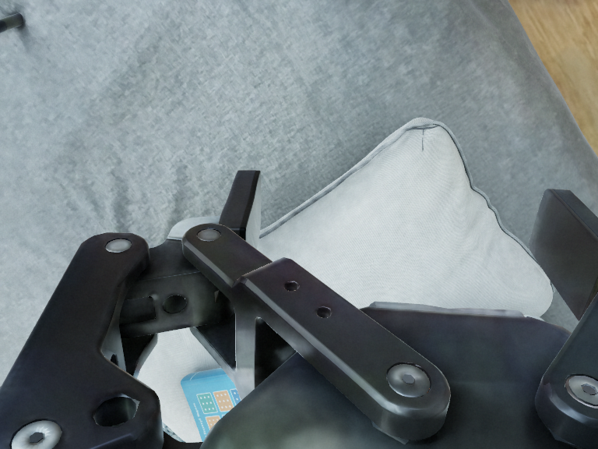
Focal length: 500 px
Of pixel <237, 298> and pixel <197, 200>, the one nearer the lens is pixel <237, 298>.
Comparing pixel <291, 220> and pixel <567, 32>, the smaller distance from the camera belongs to pixel <291, 220>.
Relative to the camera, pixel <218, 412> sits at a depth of 794 mm.
